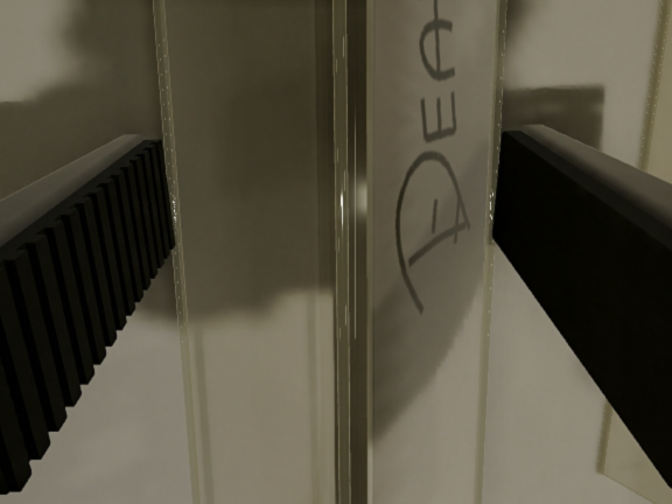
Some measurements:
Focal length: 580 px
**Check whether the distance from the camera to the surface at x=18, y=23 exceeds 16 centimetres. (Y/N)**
N

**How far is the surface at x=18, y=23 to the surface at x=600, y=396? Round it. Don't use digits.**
Fifteen centimetres

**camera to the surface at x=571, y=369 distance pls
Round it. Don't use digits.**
Fourteen centimetres

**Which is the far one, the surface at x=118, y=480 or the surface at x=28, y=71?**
The surface at x=118, y=480

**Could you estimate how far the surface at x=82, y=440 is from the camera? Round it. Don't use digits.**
Fourteen centimetres

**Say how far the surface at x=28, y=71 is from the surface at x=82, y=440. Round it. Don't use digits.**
Nine centimetres

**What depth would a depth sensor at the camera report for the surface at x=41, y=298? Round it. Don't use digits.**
Six centimetres

